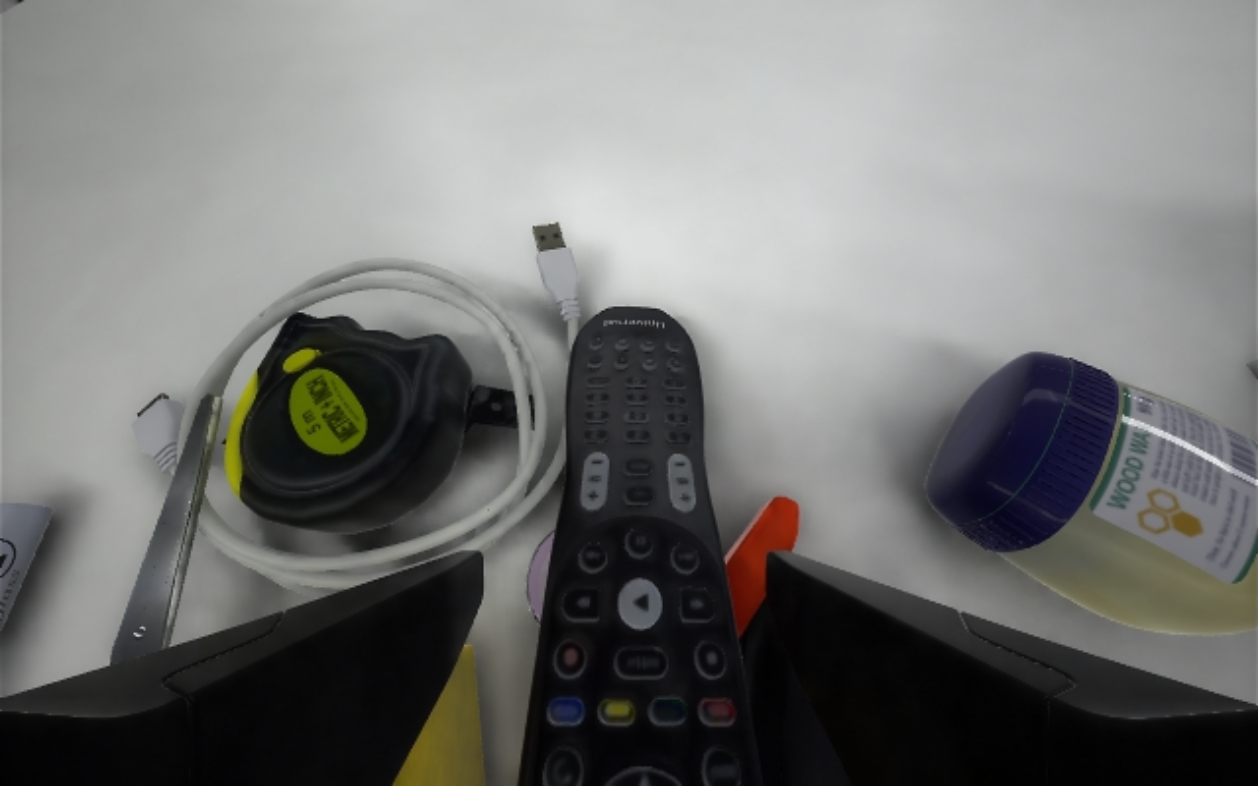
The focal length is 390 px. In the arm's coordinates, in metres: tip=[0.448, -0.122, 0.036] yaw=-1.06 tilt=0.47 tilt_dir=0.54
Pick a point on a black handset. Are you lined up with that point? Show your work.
Black handset: pixel (641, 474)
Where the gripper would land: (626, 578)
Gap right in the image ≈ 0.003 m
Gap up in the image ≈ 0.027 m
Image right, in the arm's axes = (cos(yaw), sin(yaw)) = (cos(-1.06), sin(-1.06)) = (0.489, -0.872)
Image up, in the arm's axes = (-sin(yaw), cos(yaw)) = (0.872, 0.489)
Move = gap right × image right + gap up × image up = 0.003 × (0.489, -0.872) + 0.027 × (0.872, 0.489) = (0.025, 0.011) m
New position = tip + move = (0.448, -0.122) + (0.025, 0.011) = (0.473, -0.111) m
Length of the move = √(0.025² + 0.011²) = 0.027 m
Lined up (within 0.02 m)? 0.027 ≥ 0.02, so no
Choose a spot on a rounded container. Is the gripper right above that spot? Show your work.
Rounded container: pixel (1117, 511)
Where the gripper would land: (626, 578)
Gap right in the image ≈ 0.127 m
Gap up in the image ≈ 0.016 m
Image right, in the arm's axes = (cos(yaw), sin(yaw)) = (cos(-1.06), sin(-1.06)) = (0.489, -0.872)
Image up, in the arm's axes = (-sin(yaw), cos(yaw)) = (0.872, 0.489)
Move = gap right × image right + gap up × image up = 0.127 × (0.489, -0.872) + 0.016 × (0.872, 0.489) = (0.076, -0.103) m
New position = tip + move = (0.448, -0.122) + (0.076, -0.103) = (0.524, -0.225) m
Length of the move = √(0.076² + (-0.103)²) = 0.128 m
Lined up (within 0.02 m)? 0.128 ≥ 0.02, so no
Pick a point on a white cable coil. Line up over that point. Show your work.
White cable coil: pixel (156, 439)
Where the gripper would land: (626, 578)
Gap right in the image ≈ -0.177 m
Gap up in the image ≈ 0.046 m
Image right, in the arm's axes = (cos(yaw), sin(yaw)) = (cos(-1.06), sin(-1.06)) = (0.489, -0.872)
Image up, in the arm's axes = (-sin(yaw), cos(yaw)) = (0.872, 0.489)
Move = gap right × image right + gap up × image up = -0.177 × (0.489, -0.872) + 0.046 × (0.872, 0.489) = (-0.046, 0.177) m
New position = tip + move = (0.448, -0.122) + (-0.046, 0.177) = (0.402, 0.055) m
Length of the move = √((-0.046)² + 0.177²) = 0.183 m
Lined up before moving (within 0.02 m)? 0.183 ≥ 0.02, so no
